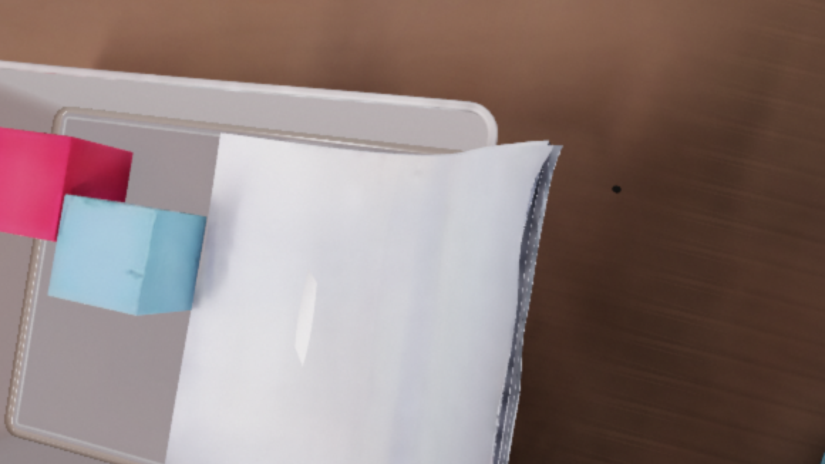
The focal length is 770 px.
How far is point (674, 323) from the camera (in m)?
0.397
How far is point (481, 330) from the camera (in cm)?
29.6
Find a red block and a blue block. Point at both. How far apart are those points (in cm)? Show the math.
Red block: pixel (56, 170), depth ≈ 44.4 cm
Blue block: pixel (152, 249), depth ≈ 42.8 cm
Gap across the image ≈ 7.5 cm
Depth gap = 44.4 − 42.8 = 1.6 cm
Straight-line distance = √(gap across the image² + depth gap²) = √(7.5² + 1.6²) = 7.7 cm
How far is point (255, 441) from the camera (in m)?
0.458
